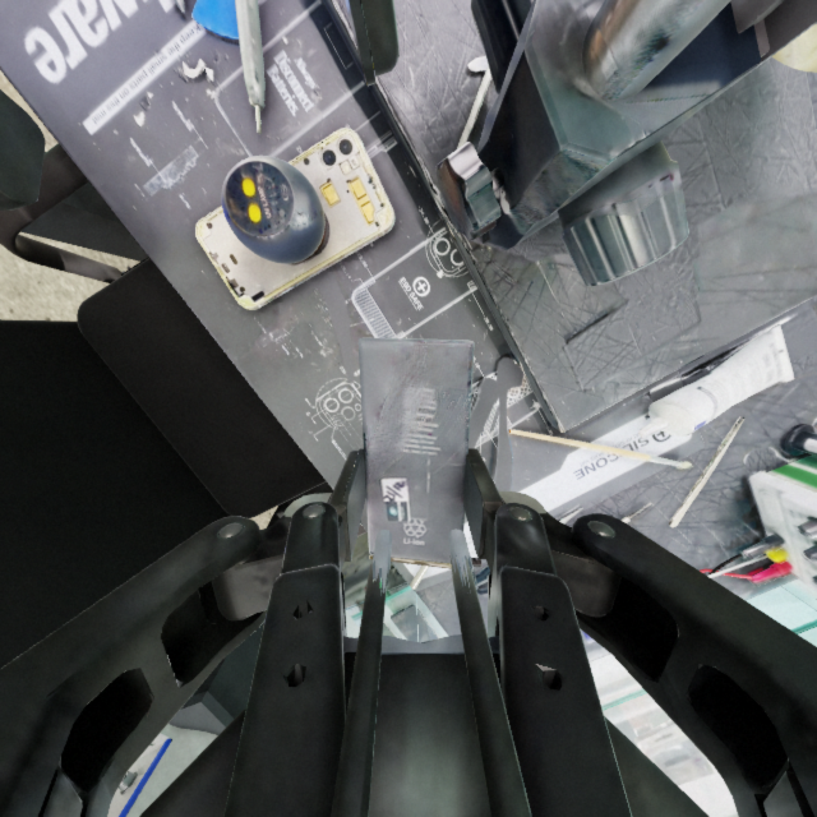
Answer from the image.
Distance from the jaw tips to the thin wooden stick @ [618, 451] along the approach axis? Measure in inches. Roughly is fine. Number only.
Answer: 6
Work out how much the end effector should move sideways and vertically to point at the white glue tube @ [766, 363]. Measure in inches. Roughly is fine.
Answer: 13 right, 1 up
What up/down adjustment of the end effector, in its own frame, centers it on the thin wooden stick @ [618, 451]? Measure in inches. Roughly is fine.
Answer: 3 down
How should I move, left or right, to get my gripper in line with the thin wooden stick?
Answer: right
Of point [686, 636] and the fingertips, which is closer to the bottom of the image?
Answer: point [686, 636]
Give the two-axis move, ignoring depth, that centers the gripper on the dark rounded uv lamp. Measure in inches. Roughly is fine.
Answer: 3 left, 5 up
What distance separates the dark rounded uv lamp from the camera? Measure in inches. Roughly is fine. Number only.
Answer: 7
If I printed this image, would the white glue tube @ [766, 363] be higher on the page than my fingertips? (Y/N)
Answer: Y
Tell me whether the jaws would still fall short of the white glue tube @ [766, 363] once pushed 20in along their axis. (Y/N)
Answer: N
